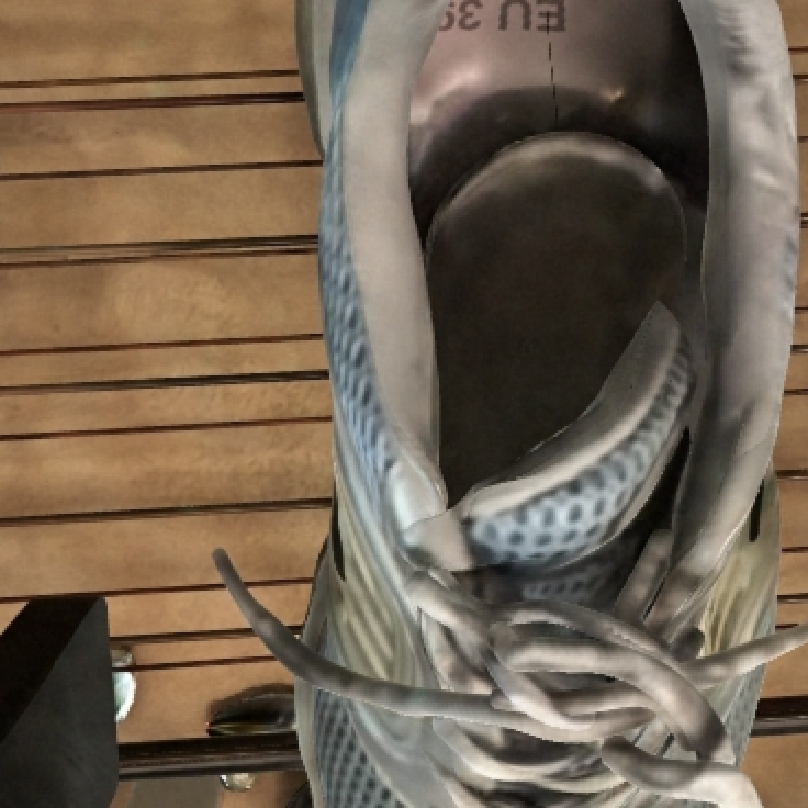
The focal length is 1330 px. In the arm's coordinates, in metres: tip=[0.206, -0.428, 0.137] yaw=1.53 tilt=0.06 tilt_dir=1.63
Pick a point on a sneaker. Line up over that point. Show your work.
Sneaker: at (497, 565)
Spot straight below the gripper: (510, 510)
Gap right in the picture ≈ -0.002 m
Gap up in the picture ≈ -0.010 m
Picture right, in the arm's axes = (cos(yaw), sin(yaw)) = (cos(1.53), sin(1.53)) = (0.041, 0.999)
Picture up, in the arm's axes = (-sin(yaw), cos(yaw)) = (-0.999, 0.041)
Move = gap right × picture right + gap up × picture up = -0.002 × (0.041, 0.999) + (-0.010) × (-0.999, 0.041) = (0.010, -0.002) m
Target = tip + move = (0.206, -0.428) + (0.010, -0.002) = (0.216, -0.430) m
Distance to move = √(0.010² + (-0.002)²) = 0.010 m
Lined up already (within 0.02 m)? 0.010 < 0.02, so yes
